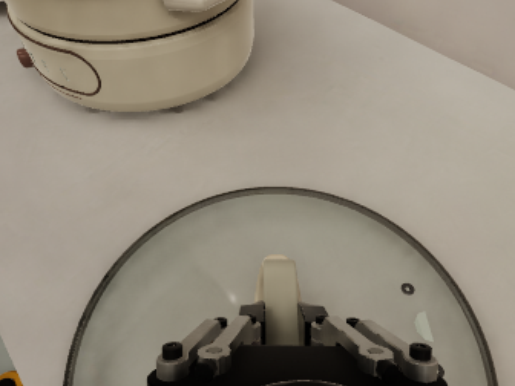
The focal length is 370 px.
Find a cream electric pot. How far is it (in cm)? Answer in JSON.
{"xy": [83, 34], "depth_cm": 35.2}
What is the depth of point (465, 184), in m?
0.371
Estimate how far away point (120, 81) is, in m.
0.387
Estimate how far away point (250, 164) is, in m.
0.388
